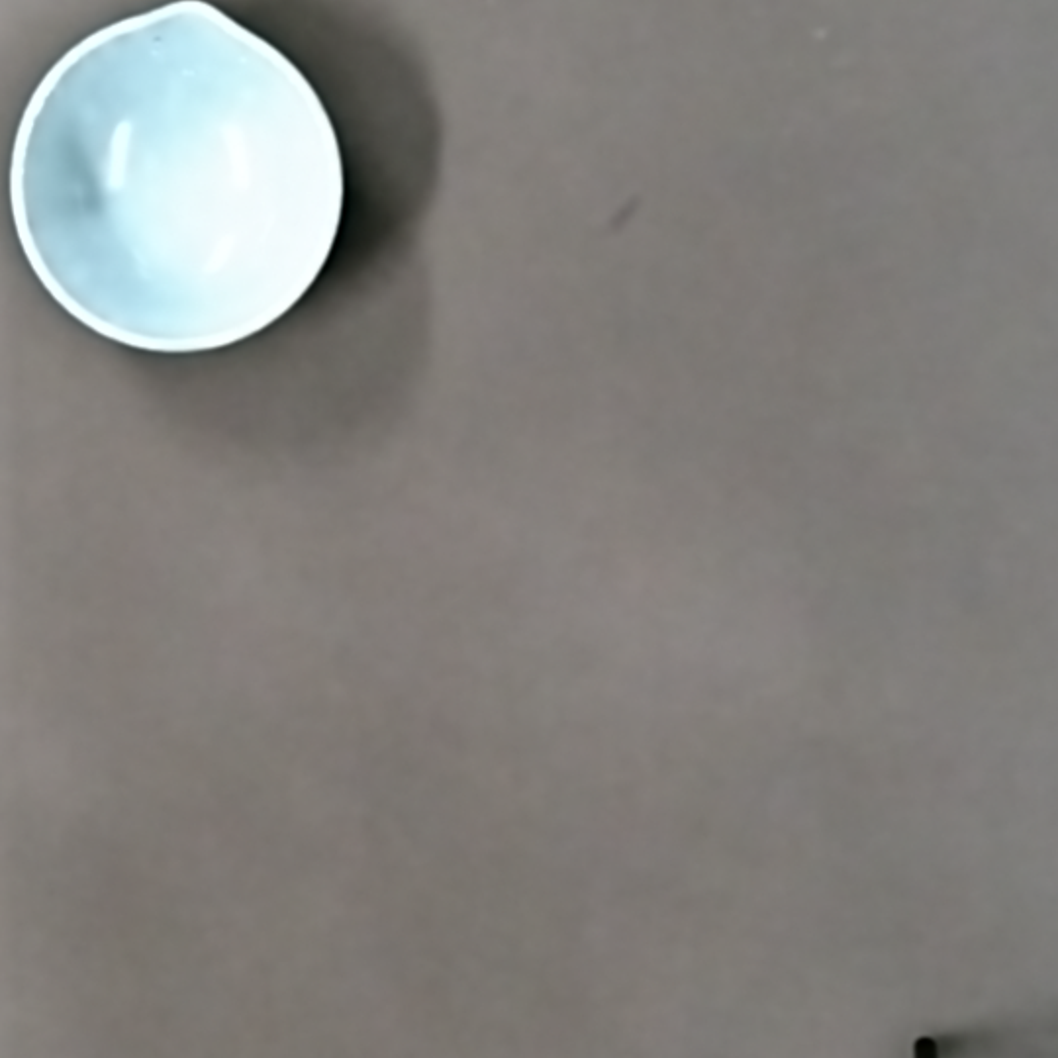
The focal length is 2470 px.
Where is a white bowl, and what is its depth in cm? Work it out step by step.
Position in the image: (118, 191)
Endpoints: (57, 64), (293, 300)
Apparent size = sqrt((293 - 57)**2 + (300 - 64)**2) = 334 px
True size ~ 6.7 cm
Distance = focal length * true size / apparent size = 2470 * 6.7 / 334 = 49.5 cm
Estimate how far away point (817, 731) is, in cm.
53.7
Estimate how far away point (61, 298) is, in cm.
50.3
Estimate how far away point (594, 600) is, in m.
0.53
